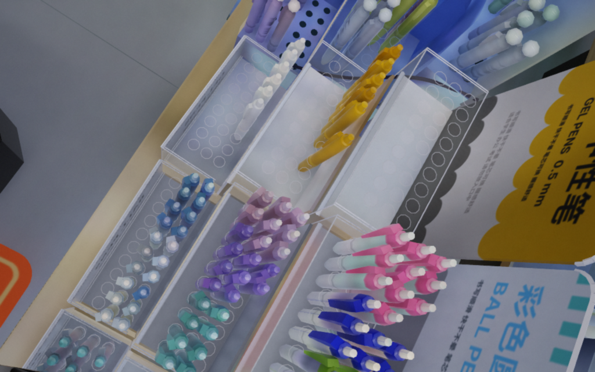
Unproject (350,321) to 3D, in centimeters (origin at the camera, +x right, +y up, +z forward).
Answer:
(3.2, -8.3, 32.6)

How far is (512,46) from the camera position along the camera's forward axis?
0.437 m

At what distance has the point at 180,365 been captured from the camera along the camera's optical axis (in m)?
0.387

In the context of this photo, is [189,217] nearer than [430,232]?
No

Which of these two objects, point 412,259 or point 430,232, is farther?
point 430,232

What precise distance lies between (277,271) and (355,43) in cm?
25.9

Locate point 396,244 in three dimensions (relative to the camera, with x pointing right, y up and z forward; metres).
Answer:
(0.064, -0.038, 0.345)

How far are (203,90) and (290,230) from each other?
242mm

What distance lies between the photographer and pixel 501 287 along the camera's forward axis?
0.316 metres

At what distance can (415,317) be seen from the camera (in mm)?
374

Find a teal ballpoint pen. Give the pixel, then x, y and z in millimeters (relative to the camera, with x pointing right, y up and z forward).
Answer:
(210, 330), at (-65, -107, 394)

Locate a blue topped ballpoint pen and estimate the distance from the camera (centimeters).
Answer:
(345, 323), 32.6 centimeters

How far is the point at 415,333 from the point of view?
14.26 inches

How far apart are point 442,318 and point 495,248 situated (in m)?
0.057

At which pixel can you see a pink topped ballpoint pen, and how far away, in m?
(368, 282), 0.340 m

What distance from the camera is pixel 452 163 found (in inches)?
18.11

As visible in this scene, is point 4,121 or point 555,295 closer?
point 555,295

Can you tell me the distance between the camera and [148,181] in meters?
0.560

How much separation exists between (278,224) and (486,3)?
0.325 meters

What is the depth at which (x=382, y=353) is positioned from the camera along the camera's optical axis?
34.3 centimetres
